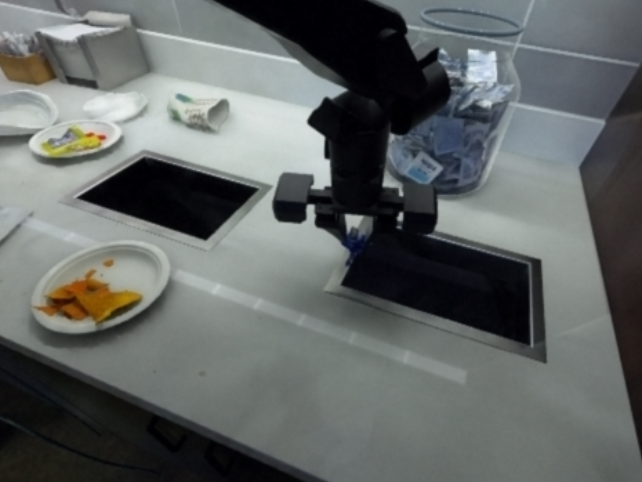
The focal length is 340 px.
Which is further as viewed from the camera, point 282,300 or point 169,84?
point 169,84

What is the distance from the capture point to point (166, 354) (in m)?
0.39

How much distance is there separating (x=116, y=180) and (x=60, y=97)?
0.41 meters

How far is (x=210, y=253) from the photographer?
0.51m

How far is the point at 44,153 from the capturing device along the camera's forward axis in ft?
2.23

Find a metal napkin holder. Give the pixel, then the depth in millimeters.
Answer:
[115, 69], 944 millimeters

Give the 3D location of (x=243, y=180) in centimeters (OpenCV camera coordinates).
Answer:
(-13.3, -10.3, 64.7)

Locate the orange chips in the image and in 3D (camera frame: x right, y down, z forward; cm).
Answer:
(95,308), at (-26.4, 8.7, 43.0)

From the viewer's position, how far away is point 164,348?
395mm

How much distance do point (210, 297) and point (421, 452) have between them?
308 millimetres

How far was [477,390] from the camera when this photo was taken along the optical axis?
343 mm

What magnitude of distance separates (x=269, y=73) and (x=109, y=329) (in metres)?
0.71

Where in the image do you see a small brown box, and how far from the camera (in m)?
[11, 51], 0.944 m

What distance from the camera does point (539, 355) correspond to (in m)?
0.37

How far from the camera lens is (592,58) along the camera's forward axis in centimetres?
59.8

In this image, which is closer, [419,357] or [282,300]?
[419,357]

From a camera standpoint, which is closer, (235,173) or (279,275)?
(279,275)

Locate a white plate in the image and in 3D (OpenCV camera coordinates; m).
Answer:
(137, 261), at (-0.247, 0.035, 0.494)

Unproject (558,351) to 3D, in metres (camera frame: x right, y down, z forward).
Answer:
(0.296, 0.140, 0.374)

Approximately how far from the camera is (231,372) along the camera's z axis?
371 millimetres

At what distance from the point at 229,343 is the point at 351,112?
285mm
